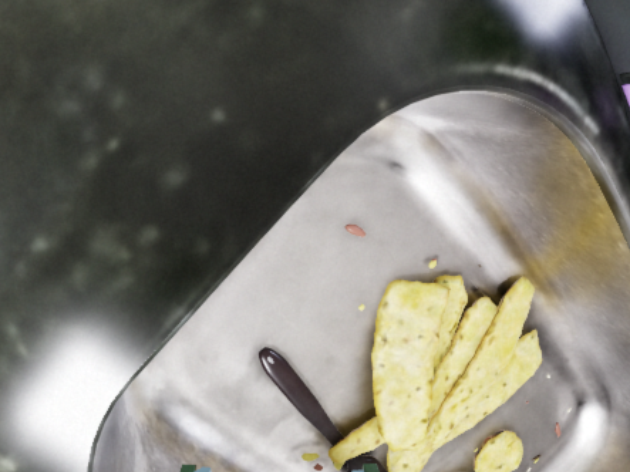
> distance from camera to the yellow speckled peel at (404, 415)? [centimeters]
approx. 37.0 centimeters
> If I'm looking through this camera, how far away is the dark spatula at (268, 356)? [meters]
approx. 0.346 meters
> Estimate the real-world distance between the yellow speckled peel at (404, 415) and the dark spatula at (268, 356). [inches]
approx. 5.2 inches
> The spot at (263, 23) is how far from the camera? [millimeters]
approx. 147 millimeters
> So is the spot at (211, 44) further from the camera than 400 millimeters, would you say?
nope
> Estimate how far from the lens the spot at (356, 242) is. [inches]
approx. 14.1 inches
